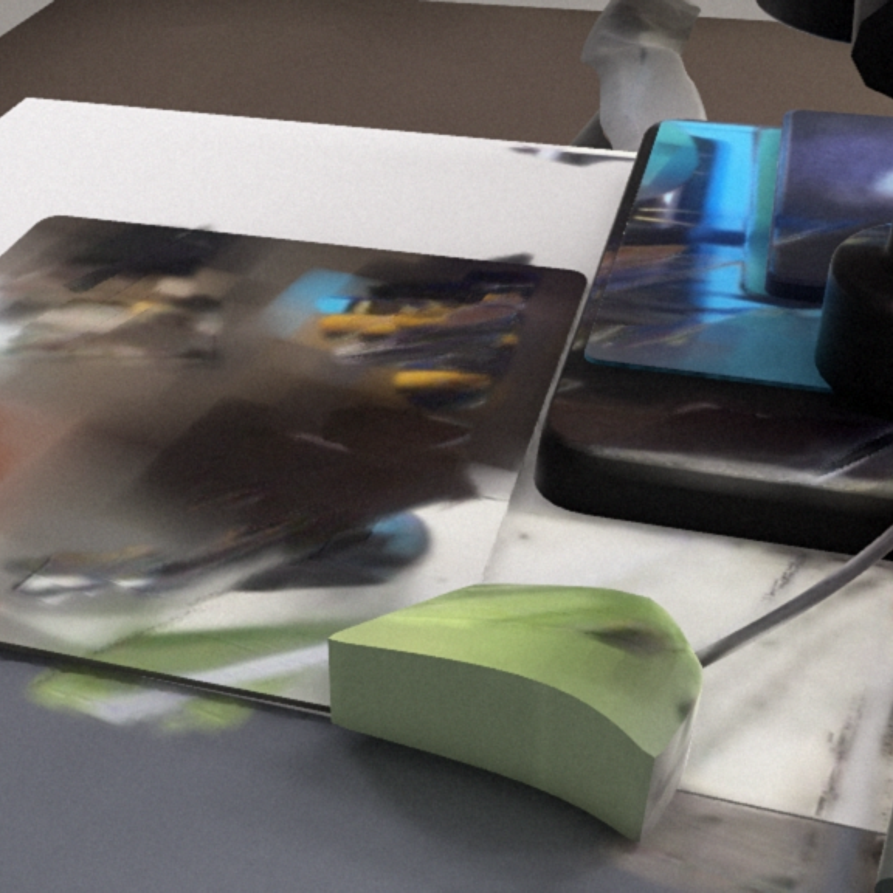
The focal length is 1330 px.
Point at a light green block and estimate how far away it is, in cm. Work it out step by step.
Location: (603, 737)
Opposite edges: (380, 617), (691, 738)
Apparent size = sqrt((691 - 380)^2 + (738 - 617)^2) = 334 px
Actual size: about 8.7 cm
Depth = focal length * actual size / apparent size = 1330 * 8.7 / 334 = 34.6 cm
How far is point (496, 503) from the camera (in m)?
0.450
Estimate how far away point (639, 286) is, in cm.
51.5
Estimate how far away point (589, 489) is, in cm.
44.2
